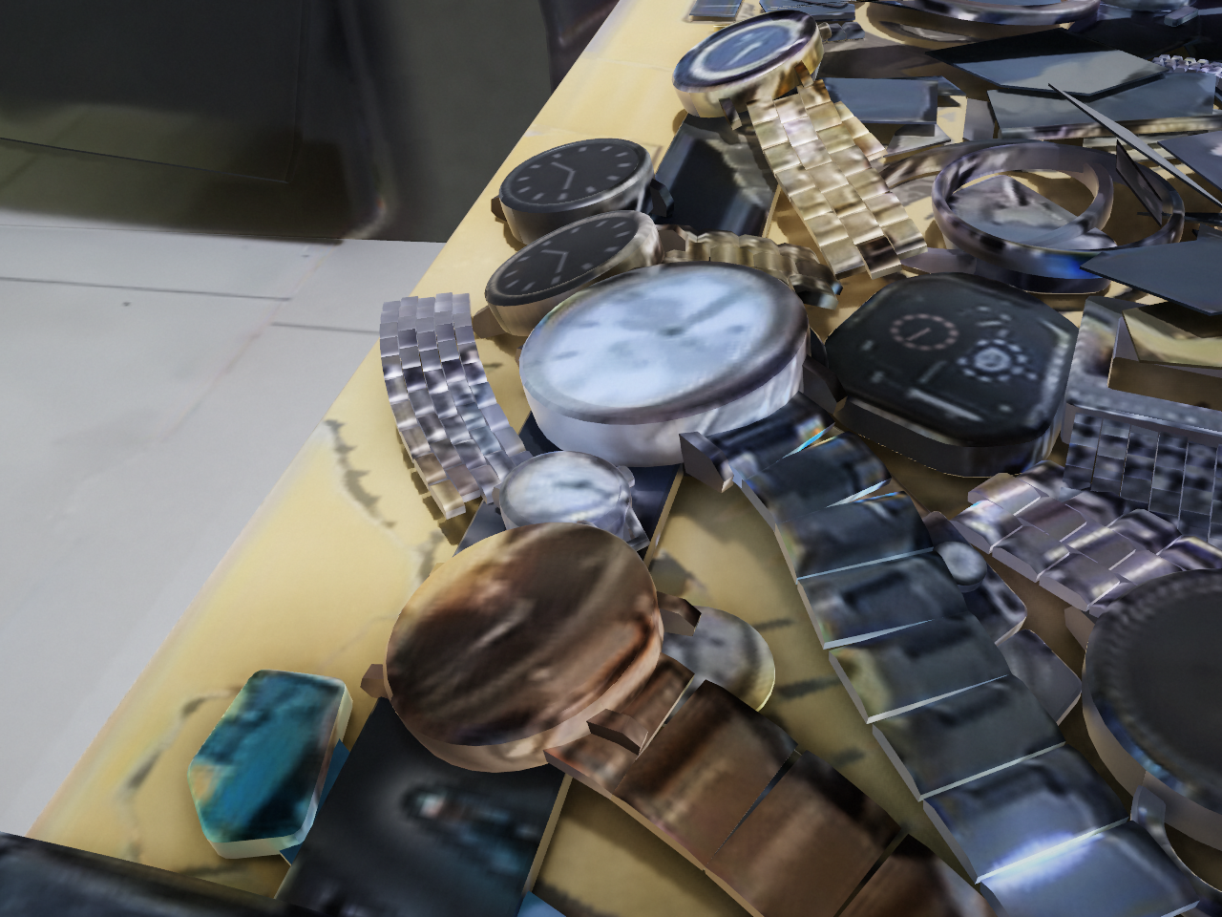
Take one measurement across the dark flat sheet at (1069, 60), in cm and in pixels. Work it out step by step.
Real size ≈ 5.6 cm
Opposite edges: (941, 48), (1169, 71)
Apparent size = sqrt((1169 - 941)^2 + (71 - 48)^2) = 229 px
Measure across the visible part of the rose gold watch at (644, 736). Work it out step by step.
Real size ≈ 6.8 cm
Opposite edges: (431, 571), (849, 895)
Apparent size = sqrt((849 - 431)^2 + (895 - 571)^2) = 529 px
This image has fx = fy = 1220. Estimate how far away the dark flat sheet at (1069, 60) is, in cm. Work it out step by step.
Depth = focal length * real size / apparent size = 1220 * 5.6 / 229 = 29.8 cm
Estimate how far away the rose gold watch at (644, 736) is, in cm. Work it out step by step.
Depth = focal length * real size / apparent size = 1220 * 6.8 / 529 = 15.7 cm
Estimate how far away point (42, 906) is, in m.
0.138
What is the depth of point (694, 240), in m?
0.242
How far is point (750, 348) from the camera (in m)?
0.193
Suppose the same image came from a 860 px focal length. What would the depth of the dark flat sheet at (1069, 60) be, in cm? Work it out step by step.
Depth = focal length * real size / apparent size = 860 * 5.6 / 229 = 21.0 cm
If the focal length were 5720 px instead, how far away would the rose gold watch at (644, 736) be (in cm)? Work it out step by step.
Depth = focal length * real size / apparent size = 5720 * 6.8 / 529 = 73.5 cm
